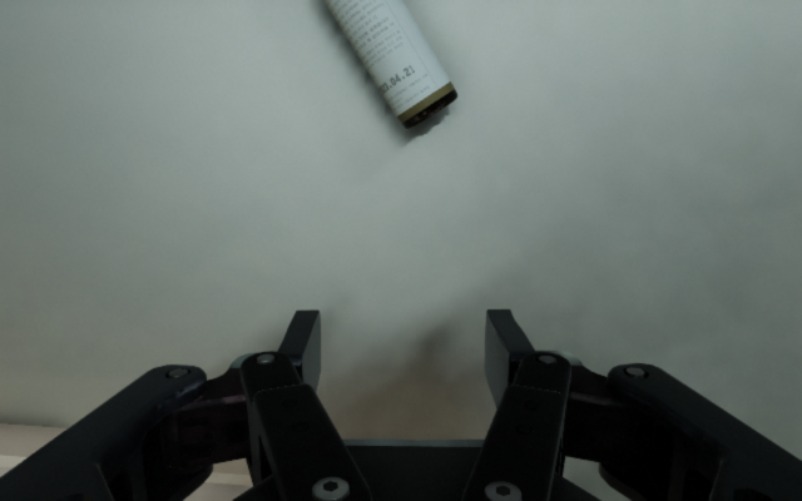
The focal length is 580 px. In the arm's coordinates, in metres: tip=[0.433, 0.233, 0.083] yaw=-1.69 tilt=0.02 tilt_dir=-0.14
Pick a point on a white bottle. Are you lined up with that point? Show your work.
White bottle: pixel (376, 26)
Going straight down, the gripper lands at: (403, 285)
Offset right in the image ≈ -0.009 m
Offset up in the image ≈ 0.101 m
Image right, in the arm's axes = (cos(yaw), sin(yaw)) = (cos(-1.69), sin(-1.69)) = (-0.119, -0.993)
Image up, in the arm's axes = (-sin(yaw), cos(yaw)) = (0.993, -0.119)
Move = offset right · image right + offset up · image up = -0.009 · (-0.119, -0.993) + 0.101 · (0.993, -0.119) = (0.101, -0.003) m
Target = tip + move = (0.433, 0.233) + (0.101, -0.003) = (0.534, 0.230) m
Length of the move = √(0.101² + (-0.003)²) = 0.101 m
Lined up (within 0.02 m)? 0.101 ≥ 0.02, so no
